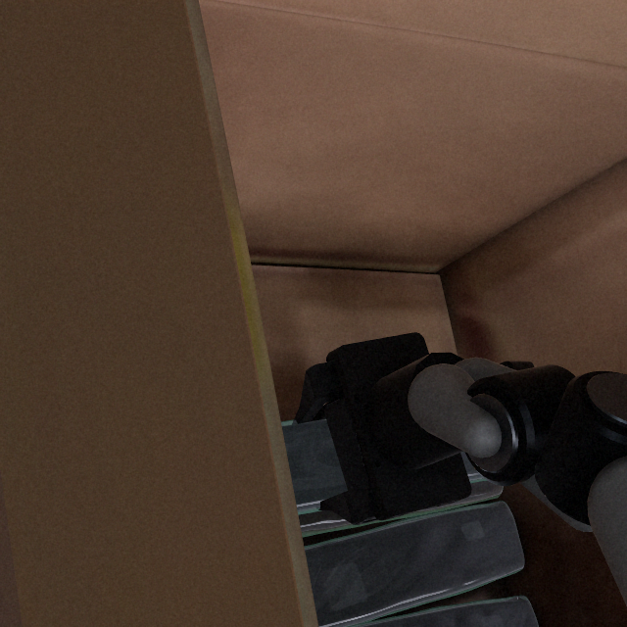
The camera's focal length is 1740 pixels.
I'd like to know the distance between pixel (316,302) and pixel (492,109). [mm] Digits only. Answer: 235
I'd like to know the distance between pixel (60,385) and pixel (616,242). [mm] Digits only. Answer: 617
I'd like to know the distance between pixel (298,572) and pixel (417,296). [mm] Digits only. Answer: 778
Could you check if pixel (298,572) is closer to the camera than 1000 millimeters? (Y/N) Answer: Y
Tell me how far into the scene pixel (492,109) sits, measured from the camera. [mm] Digits only. Answer: 1049
Which object, pixel (616,242) or pixel (60,385), has more distance to the camera? Answer: pixel (616,242)
Work out which of pixel (417,296) and pixel (592,86) is closer to the camera. Answer: pixel (592,86)
What distance is pixel (316,302) from the camera at (mm)? Digits only. Answer: 1225
